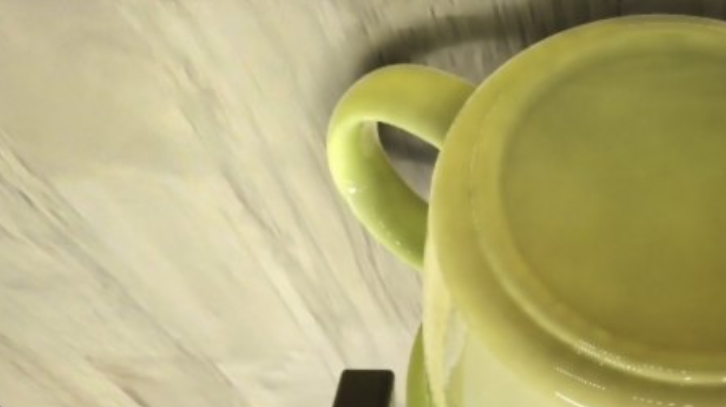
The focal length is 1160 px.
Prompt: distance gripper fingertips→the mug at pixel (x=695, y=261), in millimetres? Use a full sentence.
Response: The gap from the gripper tips to the mug at pixel (x=695, y=261) is around 26 millimetres.

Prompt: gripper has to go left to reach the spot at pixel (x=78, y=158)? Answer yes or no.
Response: yes

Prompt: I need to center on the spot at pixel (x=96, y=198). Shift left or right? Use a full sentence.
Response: With respect to the fingers, the spot at pixel (x=96, y=198) is located on the left.

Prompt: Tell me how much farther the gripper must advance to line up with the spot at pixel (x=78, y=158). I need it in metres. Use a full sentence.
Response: The gripper's remaining advance to be level with the spot at pixel (x=78, y=158) is 0.126 metres.

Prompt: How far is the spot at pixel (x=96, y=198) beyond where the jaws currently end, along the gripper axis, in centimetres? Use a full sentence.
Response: In the pointing direction, the distance still to close between the jaws and the spot at pixel (x=96, y=198) is 14.1 centimetres.

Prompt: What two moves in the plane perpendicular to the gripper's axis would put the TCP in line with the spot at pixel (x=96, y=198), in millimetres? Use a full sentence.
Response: The in-plane displacement from the gripper axis to the spot at pixel (x=96, y=198) amounts to 135 millimetres left and 16 millimetres down.

